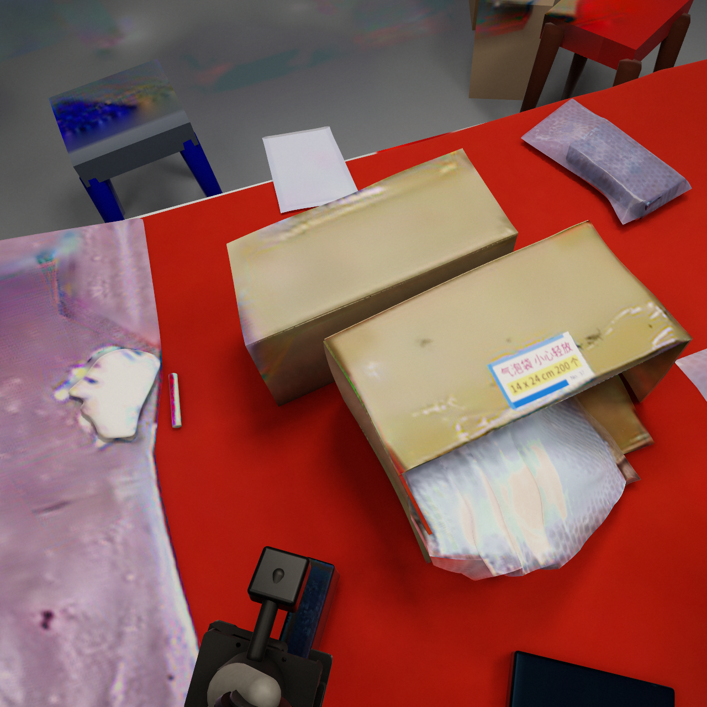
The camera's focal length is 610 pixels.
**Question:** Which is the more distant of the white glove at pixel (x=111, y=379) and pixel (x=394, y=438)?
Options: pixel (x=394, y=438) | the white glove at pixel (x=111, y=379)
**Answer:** the white glove at pixel (x=111, y=379)

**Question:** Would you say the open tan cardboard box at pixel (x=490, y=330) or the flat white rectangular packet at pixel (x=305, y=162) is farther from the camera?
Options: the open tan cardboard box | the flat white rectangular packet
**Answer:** the flat white rectangular packet

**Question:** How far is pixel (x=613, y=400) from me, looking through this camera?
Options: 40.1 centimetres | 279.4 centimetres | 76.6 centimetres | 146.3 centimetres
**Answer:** 76.6 centimetres

